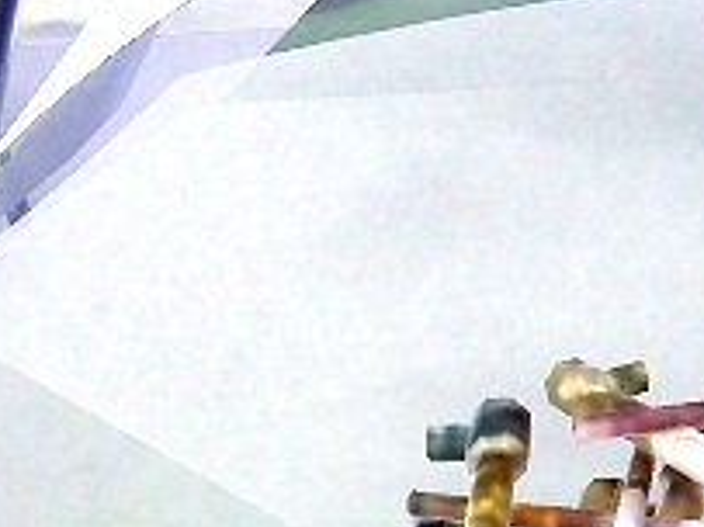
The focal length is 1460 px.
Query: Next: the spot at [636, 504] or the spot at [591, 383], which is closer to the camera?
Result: spot at [636, 504]
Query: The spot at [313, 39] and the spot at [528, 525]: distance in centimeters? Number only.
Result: 25.5
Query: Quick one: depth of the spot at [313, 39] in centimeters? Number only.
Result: 41.3
